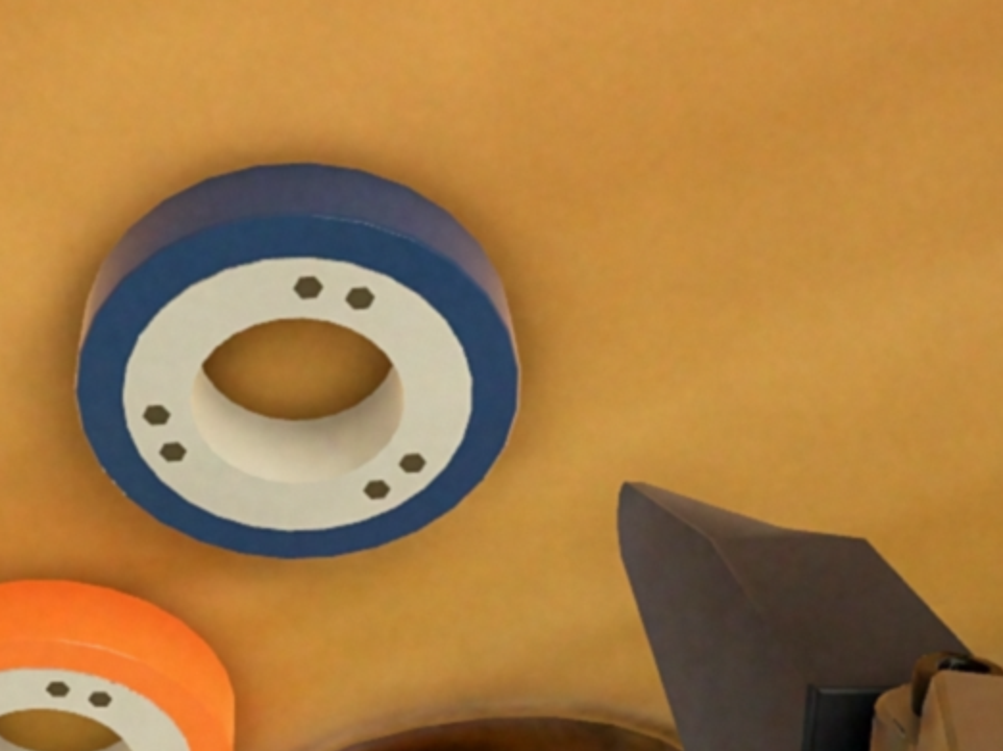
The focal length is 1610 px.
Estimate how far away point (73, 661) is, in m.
0.218
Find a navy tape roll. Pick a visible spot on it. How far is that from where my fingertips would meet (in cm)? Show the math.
Where the fingertips would meet: pixel (292, 502), depth ≈ 16.3 cm
Navy tape roll: pixel (444, 444), depth ≈ 19.4 cm
Ahead = object depth − fingertip depth = 19.4 − 16.3 = 3.1 cm
Right of the fingertips ≈ 1.8 cm
Down from the fingertips ≈ -0.4 cm
Total distance = √(ahead² + right² + down²) = √(3.1² + 1.8² + (-0.4)²) = 3.6 cm
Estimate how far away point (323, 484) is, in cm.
19.8
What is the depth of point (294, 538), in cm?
20.4
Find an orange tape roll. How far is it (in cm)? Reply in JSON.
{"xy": [50, 652], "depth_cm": 21.7}
